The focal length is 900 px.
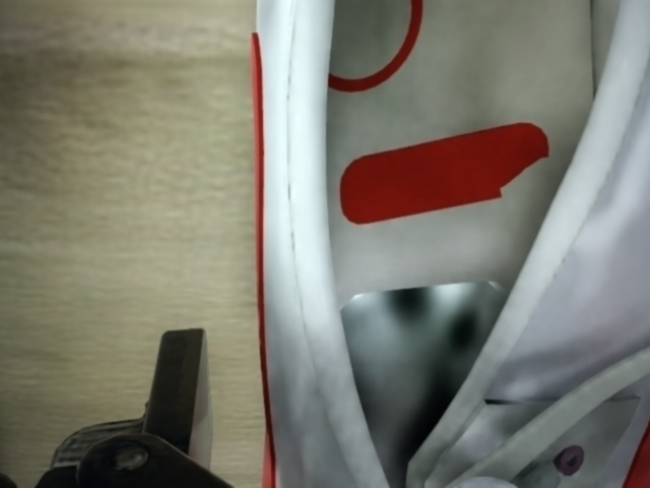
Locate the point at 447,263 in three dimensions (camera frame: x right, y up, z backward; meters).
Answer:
(0.023, -0.004, -0.170)

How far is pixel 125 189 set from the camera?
17.8cm

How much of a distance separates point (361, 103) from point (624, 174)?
53 millimetres

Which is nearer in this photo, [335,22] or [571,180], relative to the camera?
[571,180]

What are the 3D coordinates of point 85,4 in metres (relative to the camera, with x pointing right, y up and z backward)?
(-0.044, 0.044, -0.166)

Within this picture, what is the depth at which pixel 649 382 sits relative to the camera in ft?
0.465

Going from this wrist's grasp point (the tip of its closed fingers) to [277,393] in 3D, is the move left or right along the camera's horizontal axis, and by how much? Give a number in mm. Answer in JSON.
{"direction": "left", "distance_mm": 28}

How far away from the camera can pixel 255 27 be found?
169 mm

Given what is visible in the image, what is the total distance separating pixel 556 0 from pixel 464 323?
0.058 metres

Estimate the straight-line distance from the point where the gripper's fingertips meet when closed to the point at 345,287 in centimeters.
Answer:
2.0

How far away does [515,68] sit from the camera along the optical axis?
0.520 ft

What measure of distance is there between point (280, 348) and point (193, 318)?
67mm

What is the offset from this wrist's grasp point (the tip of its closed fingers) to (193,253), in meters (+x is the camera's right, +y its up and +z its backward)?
(-0.048, 0.015, -0.014)

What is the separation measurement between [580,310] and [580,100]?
0.049 meters

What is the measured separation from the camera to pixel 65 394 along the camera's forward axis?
19.3 centimetres

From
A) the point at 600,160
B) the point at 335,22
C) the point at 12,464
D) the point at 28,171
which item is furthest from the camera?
the point at 12,464

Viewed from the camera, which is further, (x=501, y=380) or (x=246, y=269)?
(x=246, y=269)

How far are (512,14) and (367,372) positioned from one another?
6.7 cm

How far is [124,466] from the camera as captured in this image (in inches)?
4.14

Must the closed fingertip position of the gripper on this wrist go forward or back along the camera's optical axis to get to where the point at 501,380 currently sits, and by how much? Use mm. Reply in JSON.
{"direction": "back", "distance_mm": 42}

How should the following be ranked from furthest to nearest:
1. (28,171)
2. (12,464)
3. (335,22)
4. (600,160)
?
(12,464) → (28,171) → (335,22) → (600,160)

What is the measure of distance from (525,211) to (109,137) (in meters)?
0.081

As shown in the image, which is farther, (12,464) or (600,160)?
(12,464)

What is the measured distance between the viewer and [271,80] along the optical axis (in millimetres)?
118

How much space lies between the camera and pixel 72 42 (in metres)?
0.168

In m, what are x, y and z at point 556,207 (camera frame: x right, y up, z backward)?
(0.031, 0.005, -0.122)

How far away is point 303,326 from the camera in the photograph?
11.6 cm
